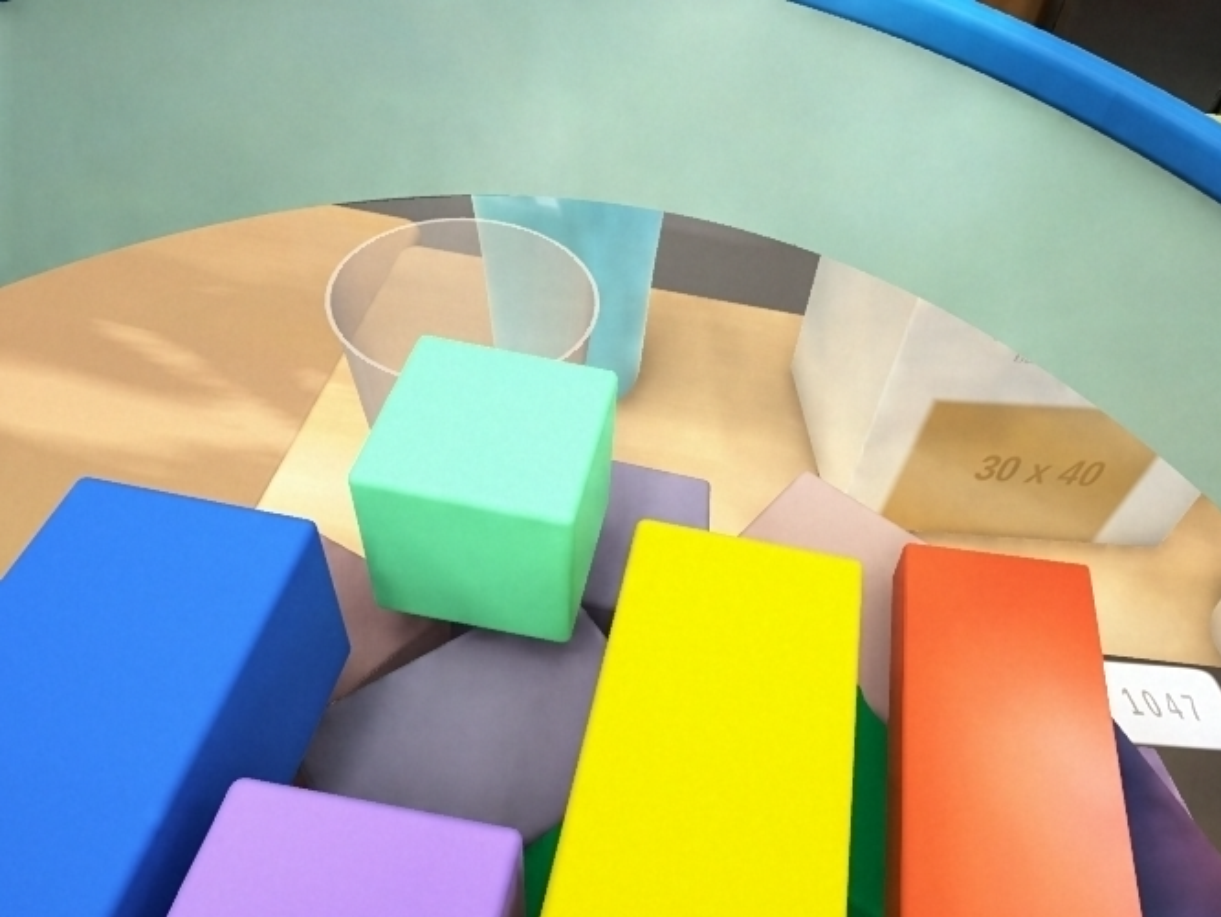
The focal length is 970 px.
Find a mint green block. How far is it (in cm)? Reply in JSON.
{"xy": [483, 474], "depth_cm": 14.5}
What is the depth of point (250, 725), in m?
0.126
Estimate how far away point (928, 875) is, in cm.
14.0
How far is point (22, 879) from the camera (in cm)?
10.2
